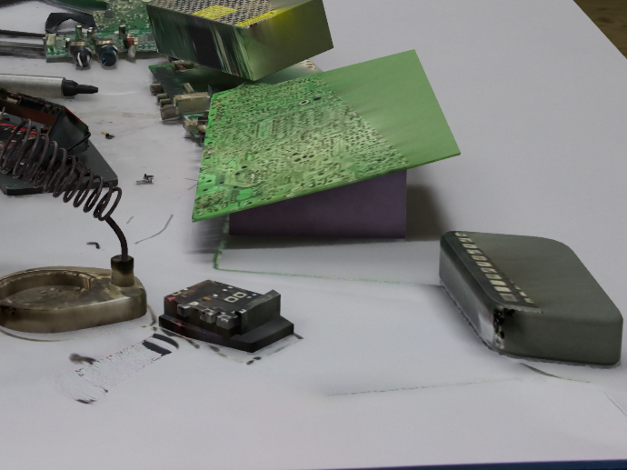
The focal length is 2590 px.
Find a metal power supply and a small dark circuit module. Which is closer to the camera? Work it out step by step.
Metal power supply: pixel (259, 45), depth ≈ 192.1 cm
Small dark circuit module: pixel (204, 313), depth ≈ 159.1 cm
Compare the depths: 159.1 < 192.1
Closer to the camera: small dark circuit module
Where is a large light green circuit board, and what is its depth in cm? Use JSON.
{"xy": [322, 159], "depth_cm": 175.4}
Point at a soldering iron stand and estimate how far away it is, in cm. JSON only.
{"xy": [38, 301], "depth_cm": 164.5}
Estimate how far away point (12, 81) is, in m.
2.057
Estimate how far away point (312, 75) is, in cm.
191.2
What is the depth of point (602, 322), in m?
1.553
